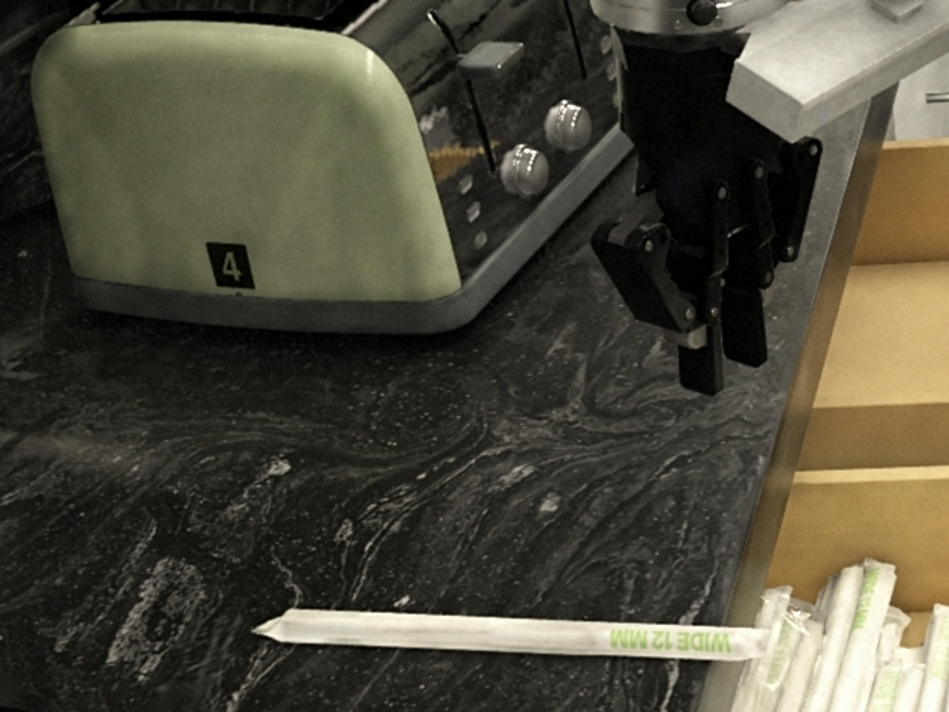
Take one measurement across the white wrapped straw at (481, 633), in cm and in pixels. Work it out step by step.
Real span: about 23.9 cm
Opposite edges: (262, 624), (767, 646)
Span in pixels = sqrt((767 - 262)^2 + (646 - 624)^2) = 505 px
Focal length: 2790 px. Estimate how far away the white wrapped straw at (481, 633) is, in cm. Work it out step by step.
Distance = focal length * real span / span in pixels = 2790 * 23.9 / 505 = 132.0 cm
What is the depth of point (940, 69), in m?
2.094
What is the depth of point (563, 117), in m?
1.588
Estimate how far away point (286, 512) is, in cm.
137.8
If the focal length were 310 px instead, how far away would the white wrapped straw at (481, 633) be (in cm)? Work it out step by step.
Distance = focal length * real span / span in pixels = 310 * 23.9 / 505 = 14.7 cm
